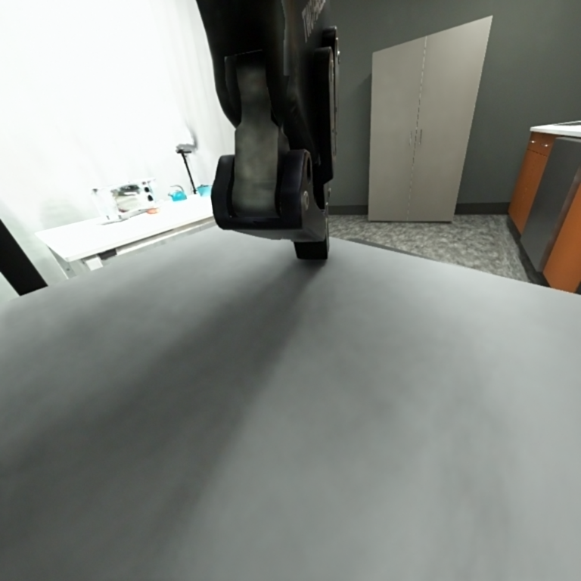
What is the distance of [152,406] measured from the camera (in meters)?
0.091

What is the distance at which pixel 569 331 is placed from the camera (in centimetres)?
8.7

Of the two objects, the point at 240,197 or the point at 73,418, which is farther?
the point at 73,418

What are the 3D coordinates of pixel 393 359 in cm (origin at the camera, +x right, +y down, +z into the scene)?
(3.7, 2.5, 9.0)

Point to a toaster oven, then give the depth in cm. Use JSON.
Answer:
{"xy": [111, 197], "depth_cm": 158.6}

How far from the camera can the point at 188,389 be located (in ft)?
0.311

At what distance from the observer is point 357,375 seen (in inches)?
3.42

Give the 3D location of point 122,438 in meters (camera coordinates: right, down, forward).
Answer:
(-0.056, 0.049, 0.082)

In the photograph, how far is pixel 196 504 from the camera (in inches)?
2.48

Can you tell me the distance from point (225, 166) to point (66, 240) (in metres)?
1.695

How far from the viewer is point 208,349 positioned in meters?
0.112

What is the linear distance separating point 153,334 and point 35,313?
0.390ft

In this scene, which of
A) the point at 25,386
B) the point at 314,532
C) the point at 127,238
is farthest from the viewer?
the point at 127,238

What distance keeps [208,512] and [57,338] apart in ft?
0.466

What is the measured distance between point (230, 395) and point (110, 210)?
2025 mm

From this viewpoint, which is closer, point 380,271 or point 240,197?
point 240,197

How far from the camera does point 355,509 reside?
0.187 ft

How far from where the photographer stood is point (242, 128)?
0.067m
